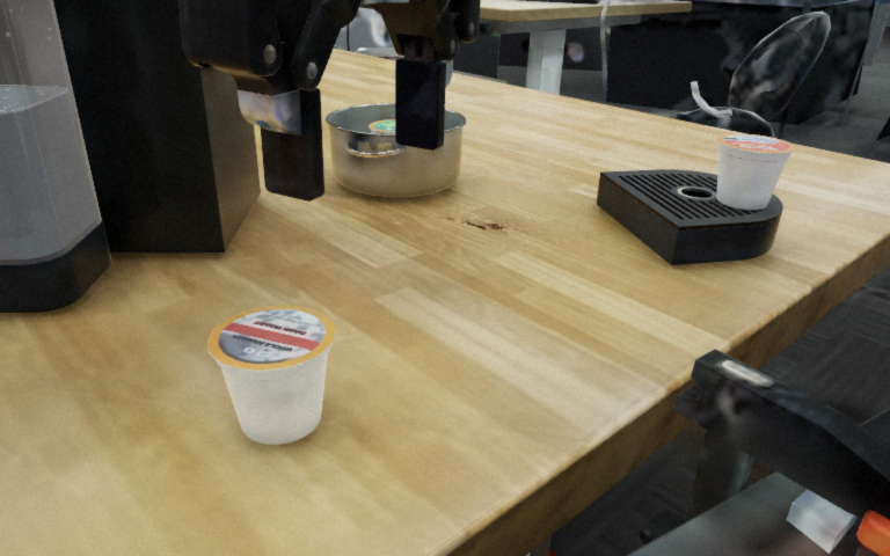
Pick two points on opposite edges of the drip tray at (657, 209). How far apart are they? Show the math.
Actual size ≈ 11.8 cm
Edges: (611, 217), (780, 217)
Apparent size = 780 − 611 = 169 px
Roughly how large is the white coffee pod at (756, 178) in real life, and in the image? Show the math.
Actual size ≈ 5.4 cm
Edges: (756, 135), (756, 209)
Apparent size = 209 − 135 = 74 px
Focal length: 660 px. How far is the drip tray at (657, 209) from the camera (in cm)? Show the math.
Depth = focal length × actual size / apparent size = 660 × 11.8 / 169 = 46.1 cm
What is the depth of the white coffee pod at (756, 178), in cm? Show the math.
Depth = focal length × actual size / apparent size = 660 × 5.4 / 74 = 48.2 cm
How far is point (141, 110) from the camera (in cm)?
39.5
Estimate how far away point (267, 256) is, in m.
0.442
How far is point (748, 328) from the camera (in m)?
0.373
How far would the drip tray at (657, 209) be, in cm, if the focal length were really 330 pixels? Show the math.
Depth = focal length × actual size / apparent size = 330 × 11.8 / 169 = 23.0 cm
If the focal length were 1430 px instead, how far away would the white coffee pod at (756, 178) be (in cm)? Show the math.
Depth = focal length × actual size / apparent size = 1430 × 5.4 / 74 = 104.4 cm
